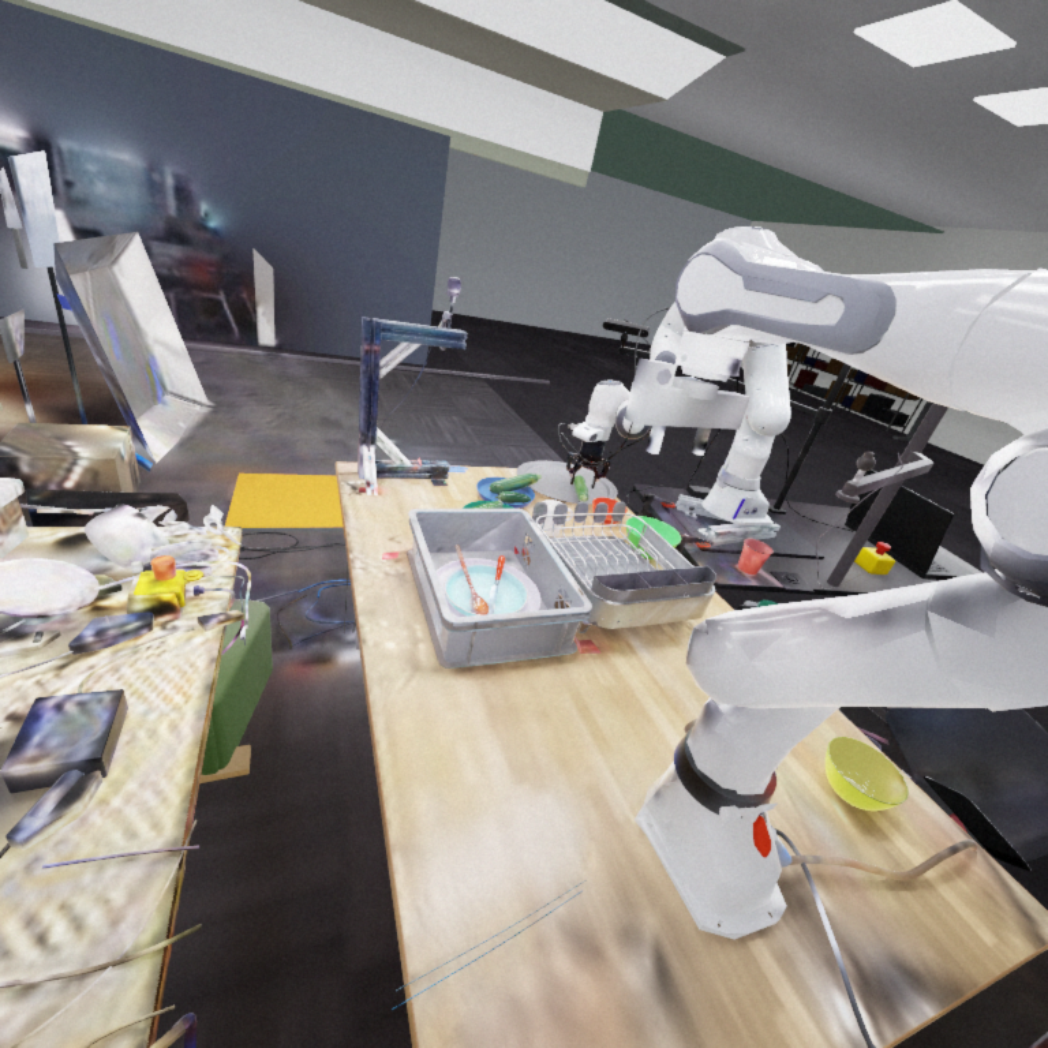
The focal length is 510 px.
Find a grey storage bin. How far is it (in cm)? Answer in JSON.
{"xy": [449, 646], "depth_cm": 91.0}
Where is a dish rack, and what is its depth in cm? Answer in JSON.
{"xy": [588, 547], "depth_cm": 137.0}
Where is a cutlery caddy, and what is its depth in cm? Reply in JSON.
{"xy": [643, 584], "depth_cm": 104.3}
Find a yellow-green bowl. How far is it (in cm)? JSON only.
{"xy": [869, 782], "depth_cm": 87.9}
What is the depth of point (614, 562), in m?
1.319
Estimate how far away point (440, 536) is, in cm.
121.9
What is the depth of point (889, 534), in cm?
176.0
